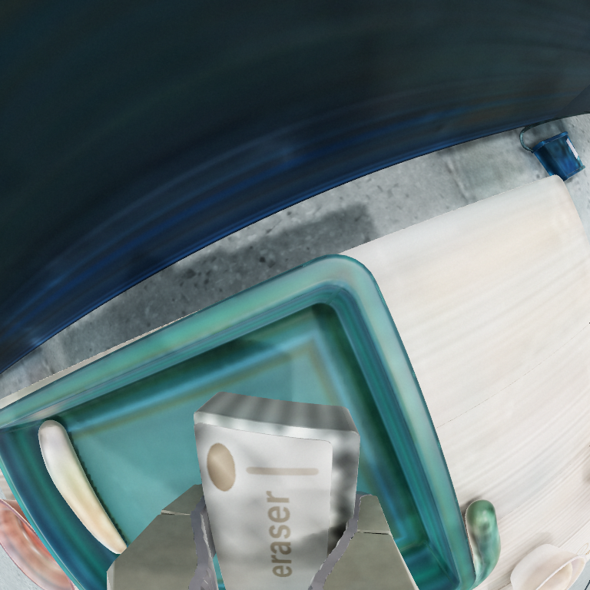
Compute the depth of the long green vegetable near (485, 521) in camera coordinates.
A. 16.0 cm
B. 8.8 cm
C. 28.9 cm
A
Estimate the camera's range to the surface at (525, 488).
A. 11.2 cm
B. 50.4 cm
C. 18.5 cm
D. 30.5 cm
C
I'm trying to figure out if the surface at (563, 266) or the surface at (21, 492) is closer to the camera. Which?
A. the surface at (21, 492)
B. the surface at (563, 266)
A
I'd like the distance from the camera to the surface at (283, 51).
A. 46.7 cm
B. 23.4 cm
B
